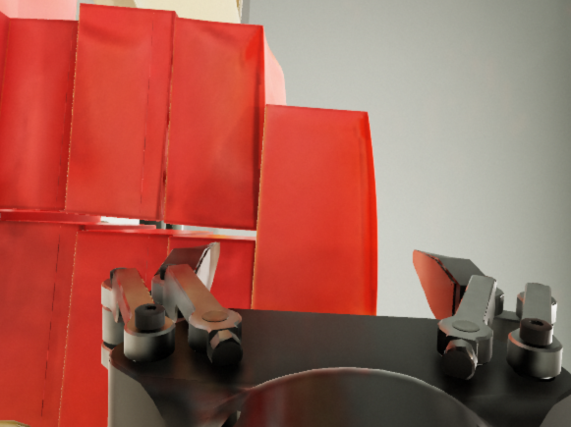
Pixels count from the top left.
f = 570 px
The horizontal offset in the image from the tool tip to point (x=346, y=174) is 1.3 cm right.
To point straight at point (x=346, y=174), the robot's hand shifts in its camera picture up.
In the eye-in-hand camera, the up/down gap between the gripper's aim and point (x=122, y=33) is 9.0 cm up.
Along where the gripper points, the separation between its tips and point (x=122, y=33) is 4.6 cm.
Along the tool axis, point (x=346, y=174) sits beyond the tool tip by 1.6 cm.
The sideways correction needed to align the end effector with point (x=122, y=33) is 8.9 cm left.
